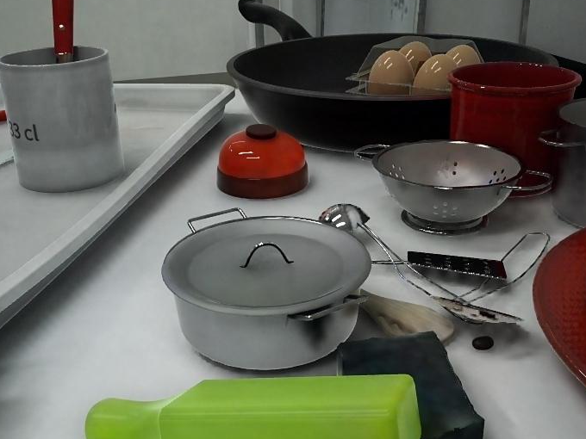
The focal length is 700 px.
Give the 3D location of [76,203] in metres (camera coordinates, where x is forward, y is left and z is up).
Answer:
(0.497, 0.155, 0.011)

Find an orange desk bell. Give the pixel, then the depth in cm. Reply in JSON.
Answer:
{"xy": [272, 175], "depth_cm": 50.4}

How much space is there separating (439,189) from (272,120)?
0.24 metres

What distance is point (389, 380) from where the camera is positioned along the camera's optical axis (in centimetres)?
24.1

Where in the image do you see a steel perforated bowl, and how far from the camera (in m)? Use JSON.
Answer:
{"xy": [426, 194], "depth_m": 0.421}

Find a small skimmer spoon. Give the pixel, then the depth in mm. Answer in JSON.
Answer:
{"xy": [476, 312], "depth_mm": 319}

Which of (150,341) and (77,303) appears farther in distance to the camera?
(77,303)

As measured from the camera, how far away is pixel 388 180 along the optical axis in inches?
17.30

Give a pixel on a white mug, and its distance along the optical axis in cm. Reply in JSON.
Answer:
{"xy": [65, 132], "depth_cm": 50.0}

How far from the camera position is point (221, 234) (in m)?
0.37

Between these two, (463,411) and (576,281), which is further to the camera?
(576,281)

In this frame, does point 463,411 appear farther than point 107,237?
No

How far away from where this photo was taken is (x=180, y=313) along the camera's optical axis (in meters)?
0.33

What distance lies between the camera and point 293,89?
1.862ft

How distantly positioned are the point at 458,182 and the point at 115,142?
258mm

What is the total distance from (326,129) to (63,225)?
228 mm

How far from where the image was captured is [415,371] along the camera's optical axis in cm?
28.7

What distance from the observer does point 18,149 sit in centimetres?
51.3

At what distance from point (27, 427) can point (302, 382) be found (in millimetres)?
121

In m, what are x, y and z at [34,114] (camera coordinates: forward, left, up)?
(0.493, 0.183, 0.075)

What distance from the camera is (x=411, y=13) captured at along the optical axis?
137.2 cm

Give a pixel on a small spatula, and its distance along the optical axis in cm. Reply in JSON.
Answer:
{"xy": [448, 262], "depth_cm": 39.4}
